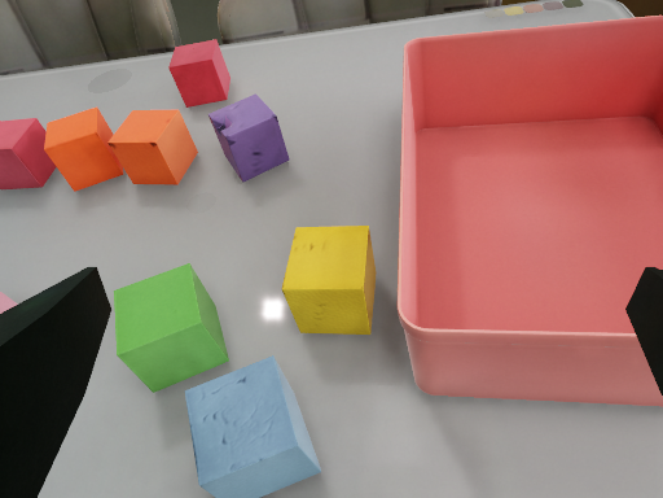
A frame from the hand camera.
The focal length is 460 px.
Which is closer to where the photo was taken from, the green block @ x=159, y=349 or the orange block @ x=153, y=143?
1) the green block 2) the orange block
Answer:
1
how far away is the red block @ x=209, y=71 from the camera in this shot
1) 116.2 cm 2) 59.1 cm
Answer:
2
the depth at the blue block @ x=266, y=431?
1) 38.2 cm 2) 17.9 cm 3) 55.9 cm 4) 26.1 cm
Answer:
4
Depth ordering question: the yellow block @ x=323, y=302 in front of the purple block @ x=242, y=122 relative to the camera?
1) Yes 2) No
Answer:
1
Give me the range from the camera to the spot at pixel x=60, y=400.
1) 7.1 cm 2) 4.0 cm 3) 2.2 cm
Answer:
1
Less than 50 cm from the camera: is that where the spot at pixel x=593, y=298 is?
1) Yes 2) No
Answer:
1
